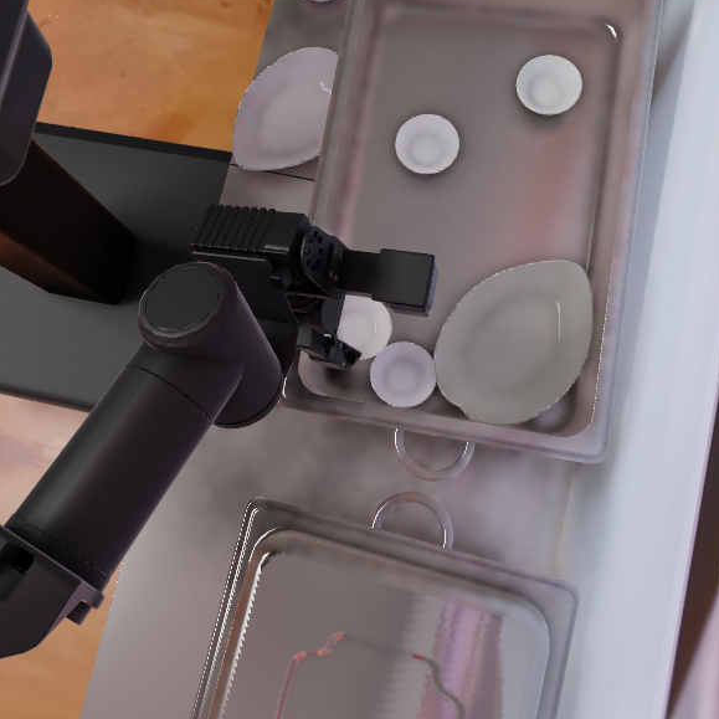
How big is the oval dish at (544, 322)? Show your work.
Physical size ≈ 16.7 cm
Edges: (513, 267), (513, 424)
Size in pixels = 424 − 267 = 157 px
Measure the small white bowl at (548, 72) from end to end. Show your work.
Physical size ≈ 7.0 cm
Edges: (516, 84), (582, 84)
Size in pixels = 582 − 516 = 66 px
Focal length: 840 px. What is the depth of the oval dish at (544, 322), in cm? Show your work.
Distance from the camera = focal length × physical size ÷ size in pixels = 840 × 16.7 ÷ 157 = 89.4 cm
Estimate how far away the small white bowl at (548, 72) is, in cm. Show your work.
Distance from the camera = focal length × physical size ÷ size in pixels = 840 × 7.0 ÷ 66 = 89.1 cm
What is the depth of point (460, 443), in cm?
102.6
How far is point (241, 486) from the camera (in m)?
1.053
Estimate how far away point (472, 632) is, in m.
0.744
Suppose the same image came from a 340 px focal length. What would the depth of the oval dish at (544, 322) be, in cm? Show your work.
Distance from the camera = focal length × physical size ÷ size in pixels = 340 × 16.7 ÷ 157 = 36.2 cm
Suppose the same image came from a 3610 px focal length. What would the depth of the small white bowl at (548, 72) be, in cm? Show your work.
Distance from the camera = focal length × physical size ÷ size in pixels = 3610 × 7.0 ÷ 66 = 382.9 cm
